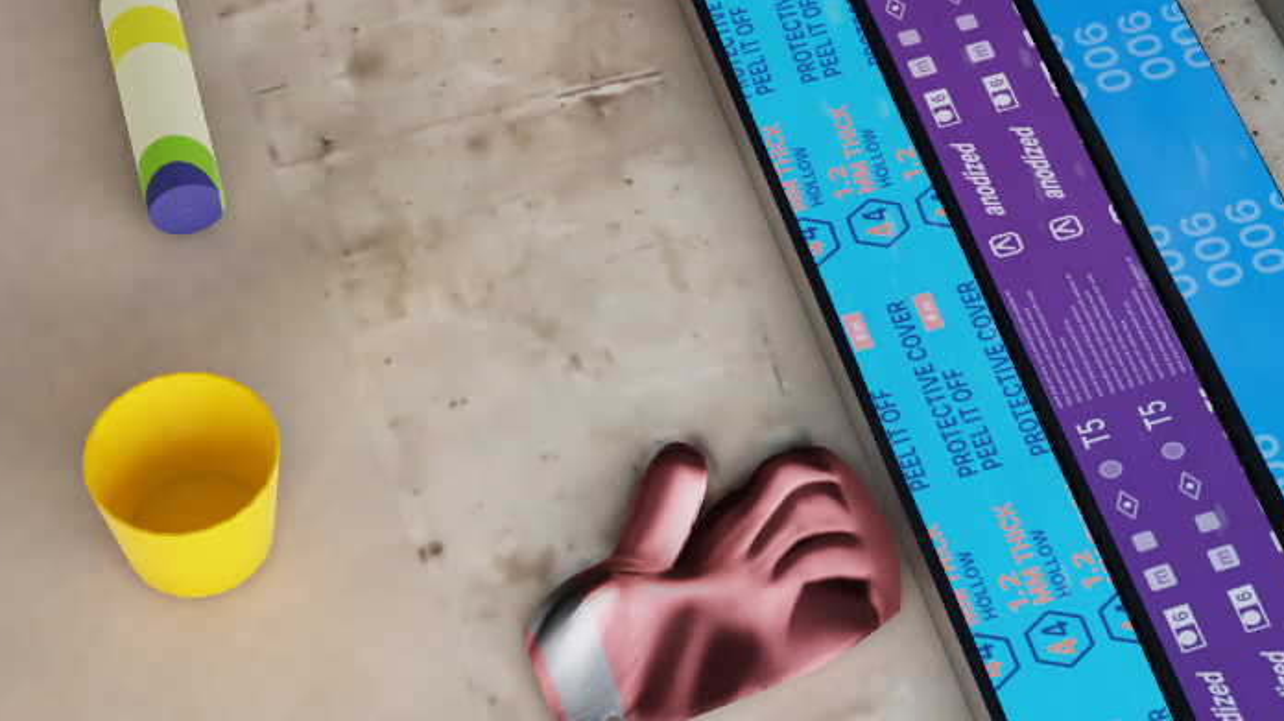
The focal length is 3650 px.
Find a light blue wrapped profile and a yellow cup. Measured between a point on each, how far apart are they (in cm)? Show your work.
Light blue wrapped profile: at (938, 487), depth ≈ 207.4 cm
Yellow cup: at (194, 439), depth ≈ 209.2 cm
Difference in the image plane ≈ 42.6 cm
Depth difference = 209.2 - 207.4 = 1.8 cm
Distance = √(difference in the image plane² + depth difference²) = √(42.6² + 1.8²) = 42.6 cm
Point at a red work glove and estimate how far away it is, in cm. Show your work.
Location: (657, 631)
Opposite edges: (525, 643), (876, 503)
Size in the image = √((876 - 525)² + (643 - 503)²) = 378 px
Real size ≈ 21.6 cm
Depth = focal length · real size / size in the image = 3650 · 21.6 / 378 = 208.6 cm
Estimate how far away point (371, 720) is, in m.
2.017
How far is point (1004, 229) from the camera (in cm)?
219.0
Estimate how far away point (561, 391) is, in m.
2.157
